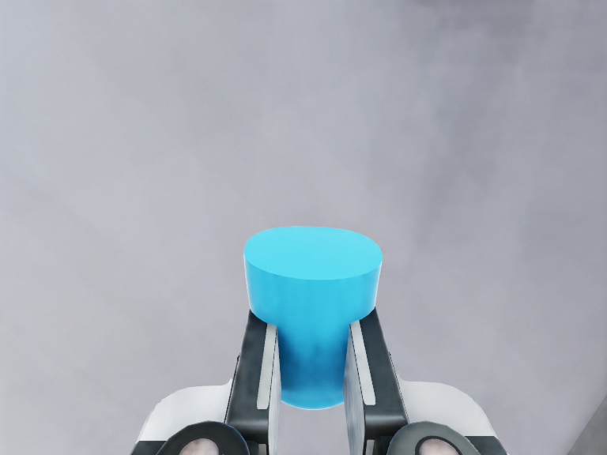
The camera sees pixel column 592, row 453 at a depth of 217 mm.
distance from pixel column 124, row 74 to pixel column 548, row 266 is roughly 202 mm
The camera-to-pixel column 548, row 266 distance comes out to 174 mm.
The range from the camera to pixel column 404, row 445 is 45 mm.
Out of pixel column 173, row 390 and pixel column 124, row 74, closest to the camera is pixel column 124, row 74.
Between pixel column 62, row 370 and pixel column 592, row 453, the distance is 310 mm.
